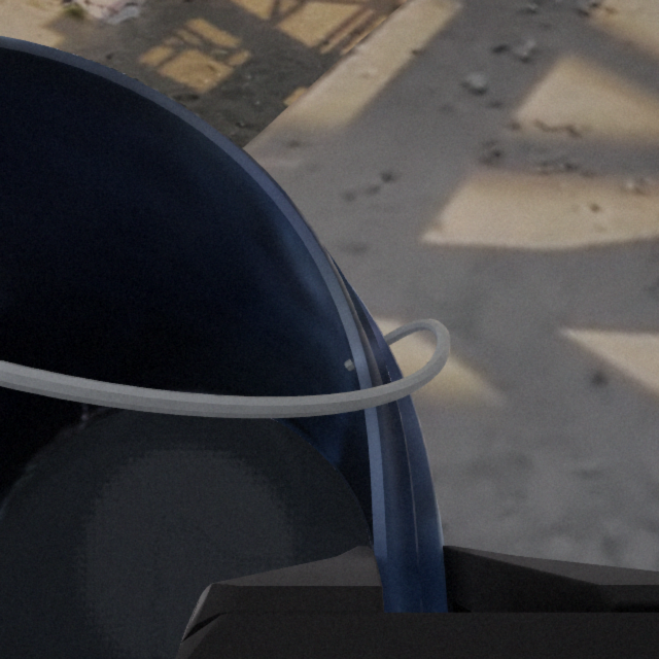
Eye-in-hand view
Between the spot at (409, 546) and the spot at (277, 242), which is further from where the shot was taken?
the spot at (277, 242)
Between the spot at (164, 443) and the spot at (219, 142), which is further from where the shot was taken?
the spot at (164, 443)
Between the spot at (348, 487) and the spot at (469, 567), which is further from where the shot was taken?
the spot at (348, 487)
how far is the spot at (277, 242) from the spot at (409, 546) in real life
about 7.4 centimeters
